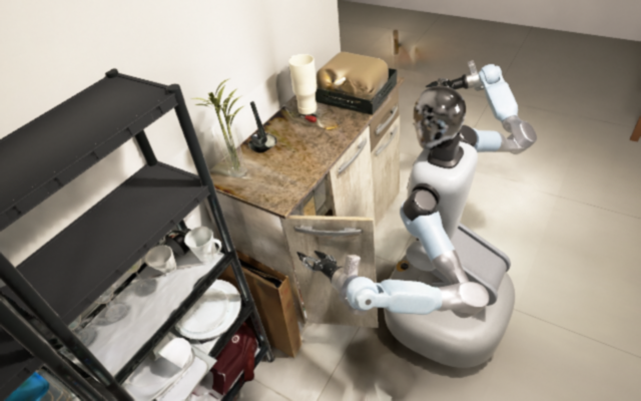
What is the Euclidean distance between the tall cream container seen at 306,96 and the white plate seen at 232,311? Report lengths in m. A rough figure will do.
1.0 metres or so.
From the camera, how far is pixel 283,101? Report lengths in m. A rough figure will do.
Its depth is about 2.2 metres.
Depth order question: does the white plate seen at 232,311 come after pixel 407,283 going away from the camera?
Yes.
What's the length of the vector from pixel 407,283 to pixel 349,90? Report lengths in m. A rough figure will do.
Best guess: 1.0 metres.
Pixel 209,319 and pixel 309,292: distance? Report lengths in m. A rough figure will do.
~0.4 metres
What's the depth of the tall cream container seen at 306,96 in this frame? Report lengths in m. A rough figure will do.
That's 2.0 metres.
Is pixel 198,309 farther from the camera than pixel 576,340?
No.
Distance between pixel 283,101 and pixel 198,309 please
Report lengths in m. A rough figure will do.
The distance is about 1.0 metres.
